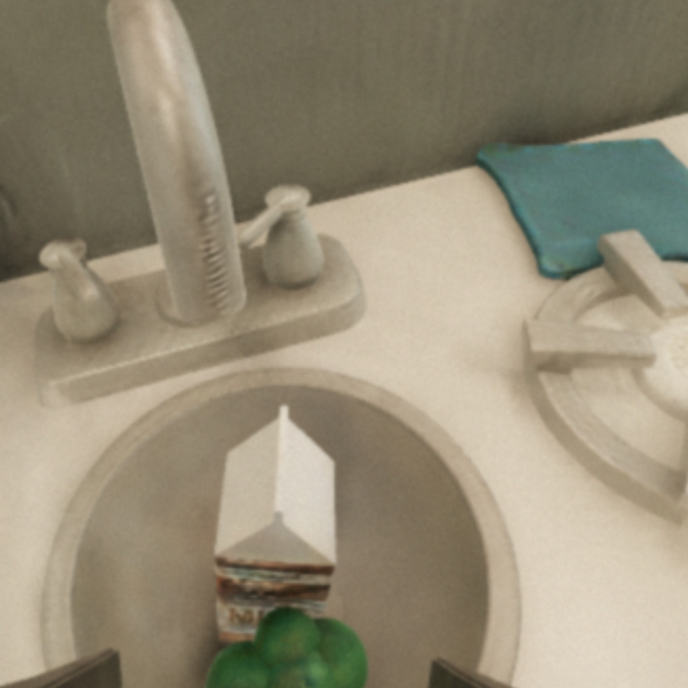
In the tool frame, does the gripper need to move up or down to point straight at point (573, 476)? down
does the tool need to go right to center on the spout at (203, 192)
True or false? false
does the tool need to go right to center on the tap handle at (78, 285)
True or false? false
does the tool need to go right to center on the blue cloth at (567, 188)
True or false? true
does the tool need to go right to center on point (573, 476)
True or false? true
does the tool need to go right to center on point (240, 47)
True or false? false
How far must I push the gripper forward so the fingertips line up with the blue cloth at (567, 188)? 23.2 cm
